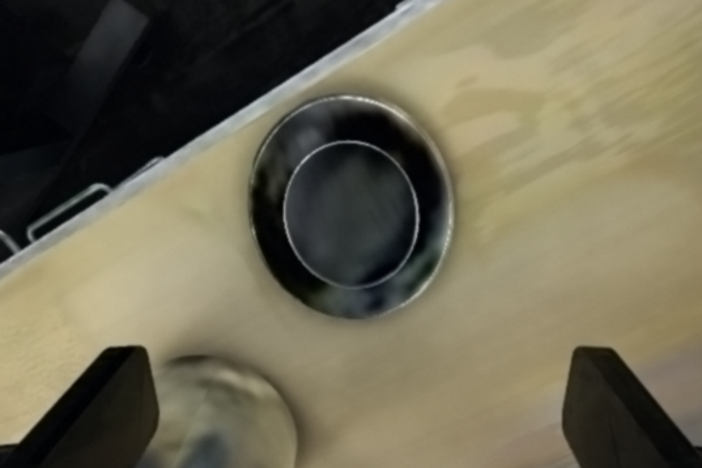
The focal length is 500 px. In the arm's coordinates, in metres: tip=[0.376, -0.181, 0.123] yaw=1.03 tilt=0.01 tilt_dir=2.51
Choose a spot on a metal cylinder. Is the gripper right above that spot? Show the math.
Metal cylinder: at (351, 251)
Spot straight below the gripper: (365, 226)
Gap right in the image ~ -0.006 m
Gap up in the image ~ -0.011 m
Image right, in the arm's axes = (cos(yaw), sin(yaw)) = (cos(1.03), sin(1.03)) = (0.515, 0.857)
Image up, in the arm's axes = (-sin(yaw), cos(yaw)) = (-0.857, 0.515)
Move = gap right * image right + gap up * image up = -0.006 * (0.515, 0.857) + (-0.011) * (-0.857, 0.515) = (0.006, -0.011) m
New position = tip + move = (0.376, -0.181) + (0.006, -0.011) = (0.382, -0.192) m
Distance to move = sqrt(0.006**2 + (-0.011)**2) = 0.013 m
Lined up (within 0.02 m)? 0.013 < 0.02, so yes
